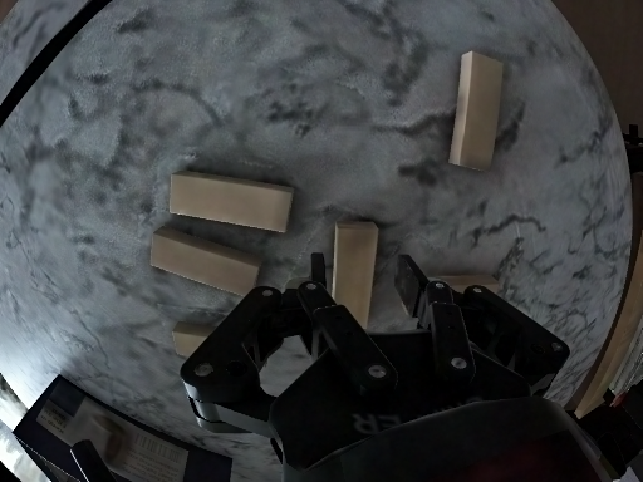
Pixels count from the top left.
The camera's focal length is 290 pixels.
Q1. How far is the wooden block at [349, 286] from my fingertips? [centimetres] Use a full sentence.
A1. From the end effector fingertips to the wooden block at [349, 286] it is 2.0 cm.

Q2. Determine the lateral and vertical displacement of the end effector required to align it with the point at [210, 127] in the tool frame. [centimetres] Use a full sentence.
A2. You point straight at the point at [210, 127] after moving 9.1 cm left and 8.5 cm up.

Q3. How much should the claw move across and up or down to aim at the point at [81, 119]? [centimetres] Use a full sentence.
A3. In the wrist camera view, aligning the jaws with the point at [81, 119] takes a move of 19.9 cm left and 10.7 cm up.

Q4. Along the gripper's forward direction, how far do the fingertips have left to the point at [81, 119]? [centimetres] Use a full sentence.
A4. The along-axis distance from the fingertips to the point at [81, 119] works out to 2.3 cm.

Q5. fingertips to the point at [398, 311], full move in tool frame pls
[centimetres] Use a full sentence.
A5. Relative to the gripper's fingertips, the point at [398, 311] is positioned 3.7 cm right, 5.1 cm down and 2.3 cm forward.

